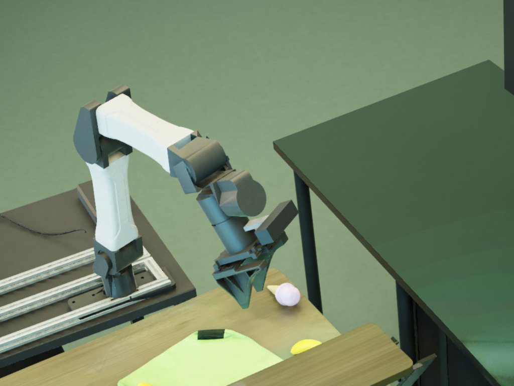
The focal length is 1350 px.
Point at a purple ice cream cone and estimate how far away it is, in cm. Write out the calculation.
Location: (282, 294)
Edge pixels: (276, 299), (293, 286)
Size in the image = sqrt((293 - 276)^2 + (299 - 286)^2) = 21 px
Physical size ≈ 4.0 cm
Distance from the camera = focal length * physical size / size in the image = 1350 * 4.0 / 21 = 257.1 cm
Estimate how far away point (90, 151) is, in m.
2.301
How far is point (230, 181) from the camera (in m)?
2.082
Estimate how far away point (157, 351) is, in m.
2.371
